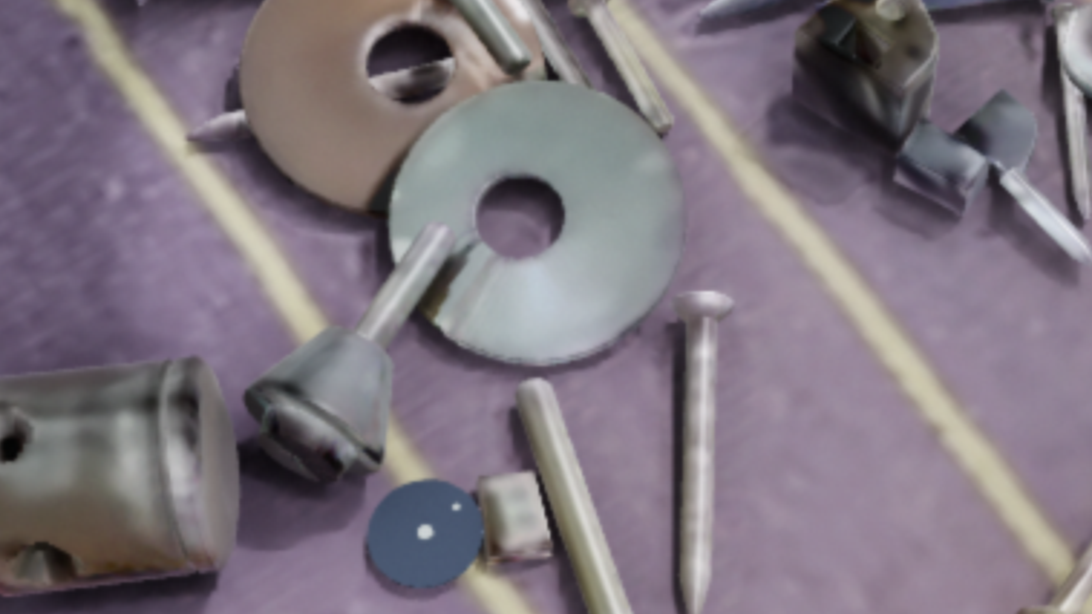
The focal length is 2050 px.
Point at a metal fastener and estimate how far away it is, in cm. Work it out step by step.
Pixel: (698, 497)
Endpoints: (703, 291), (703, 610)
Apparent size = 610 - 291 = 319 px
Real size ≈ 3.0 cm
Distance = focal length * real size / apparent size = 2050 * 3.0 / 319 = 19.3 cm
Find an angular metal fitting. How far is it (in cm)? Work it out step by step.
Pixel: (857, 67)
Endpoints: (808, 20), (933, 92)
Apparent size = sqrt((933 - 808)^2 + (92 - 20)^2) = 144 px
Real size ≈ 1.4 cm
Distance = focal length * real size / apparent size = 2050 * 1.4 / 144 = 19.9 cm
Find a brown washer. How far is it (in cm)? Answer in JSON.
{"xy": [367, 134], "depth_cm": 19.8}
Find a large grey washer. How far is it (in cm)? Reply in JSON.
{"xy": [623, 240], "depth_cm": 19.5}
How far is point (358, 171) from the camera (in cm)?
19.7
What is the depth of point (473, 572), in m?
0.184
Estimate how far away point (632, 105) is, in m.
0.206
